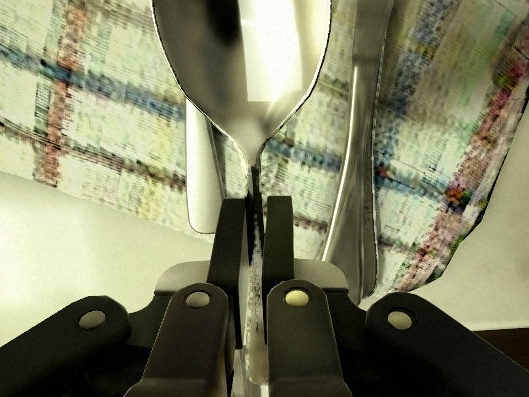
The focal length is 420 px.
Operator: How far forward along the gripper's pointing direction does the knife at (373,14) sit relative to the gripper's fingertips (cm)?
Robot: Around 6.1 centimeters.
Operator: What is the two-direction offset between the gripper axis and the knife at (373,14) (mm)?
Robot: Right 41 millimeters and up 53 millimeters.
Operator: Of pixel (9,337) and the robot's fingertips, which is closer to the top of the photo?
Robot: The robot's fingertips.
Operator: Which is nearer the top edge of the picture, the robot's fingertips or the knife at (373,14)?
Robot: The knife at (373,14).
